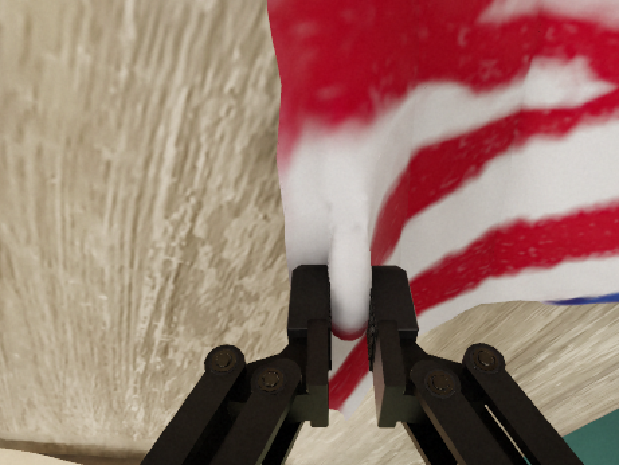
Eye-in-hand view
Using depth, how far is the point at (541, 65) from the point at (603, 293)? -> 5.8 inches
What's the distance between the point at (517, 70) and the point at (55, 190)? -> 7.6 inches
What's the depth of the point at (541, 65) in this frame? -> 5.7 inches
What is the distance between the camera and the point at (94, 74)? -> 6.4 inches
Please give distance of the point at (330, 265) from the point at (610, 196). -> 6.1 inches
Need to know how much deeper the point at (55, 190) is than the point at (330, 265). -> 4.1 inches
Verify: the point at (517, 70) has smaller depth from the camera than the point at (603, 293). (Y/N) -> Y
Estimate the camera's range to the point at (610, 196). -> 7.3 inches
